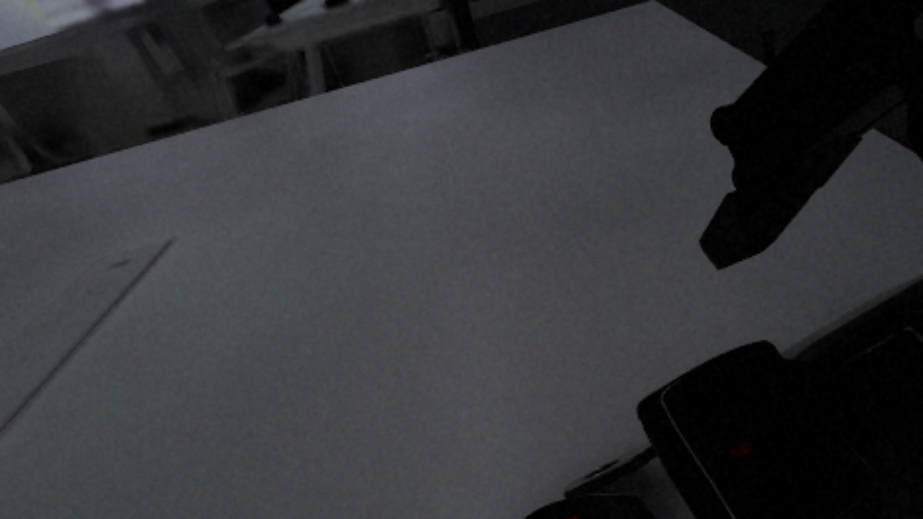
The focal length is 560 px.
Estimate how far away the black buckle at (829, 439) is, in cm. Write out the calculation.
Physical size ~ 4.4 cm
Opposite edges: (780, 353), (862, 497)
Size in pixels = sqrt((862 - 780)**2 + (497 - 353)**2) = 166 px
Distance from the camera = focal length * physical size / size in pixels = 560 * 4.4 / 166 = 14.8 cm
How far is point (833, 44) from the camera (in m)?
0.089
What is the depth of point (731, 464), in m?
0.152
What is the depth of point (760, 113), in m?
0.106
